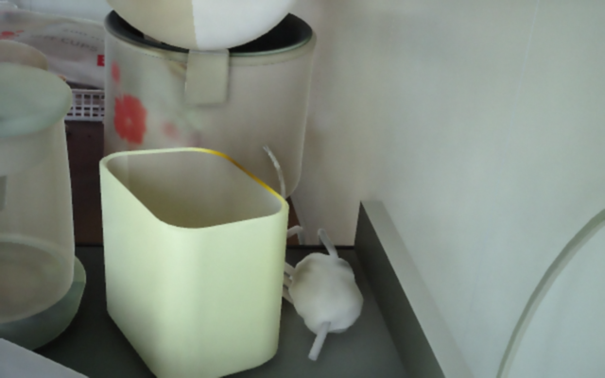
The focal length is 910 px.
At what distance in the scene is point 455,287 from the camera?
705 millimetres

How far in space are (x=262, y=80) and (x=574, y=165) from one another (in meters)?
0.57

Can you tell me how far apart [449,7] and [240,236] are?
251 mm

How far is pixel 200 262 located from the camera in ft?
2.16

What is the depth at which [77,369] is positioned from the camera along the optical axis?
0.71 meters

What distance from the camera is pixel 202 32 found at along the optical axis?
0.96 meters

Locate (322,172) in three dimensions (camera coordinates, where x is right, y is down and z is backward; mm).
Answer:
(26, -21, -1180)

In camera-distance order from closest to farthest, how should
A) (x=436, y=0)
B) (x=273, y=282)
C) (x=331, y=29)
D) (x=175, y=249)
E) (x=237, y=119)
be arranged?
(x=175, y=249)
(x=273, y=282)
(x=436, y=0)
(x=237, y=119)
(x=331, y=29)

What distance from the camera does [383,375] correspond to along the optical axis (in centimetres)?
74.5

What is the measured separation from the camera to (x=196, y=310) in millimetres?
675

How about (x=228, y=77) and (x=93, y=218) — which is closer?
(x=228, y=77)

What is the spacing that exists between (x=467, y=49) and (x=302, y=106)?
1.506 feet

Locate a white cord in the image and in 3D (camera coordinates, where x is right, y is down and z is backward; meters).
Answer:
(314, 279), at (0.010, 0.078, -0.786)

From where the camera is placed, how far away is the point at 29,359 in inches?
23.61

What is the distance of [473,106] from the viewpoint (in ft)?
2.22

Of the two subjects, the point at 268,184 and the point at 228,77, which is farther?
the point at 268,184

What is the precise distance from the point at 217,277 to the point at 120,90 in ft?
1.54

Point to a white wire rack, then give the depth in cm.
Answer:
(74, 111), 136.3 cm

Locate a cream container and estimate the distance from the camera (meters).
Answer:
(161,292), 0.672 meters

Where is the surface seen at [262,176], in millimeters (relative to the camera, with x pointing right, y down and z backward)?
(-49, -16, -1108)
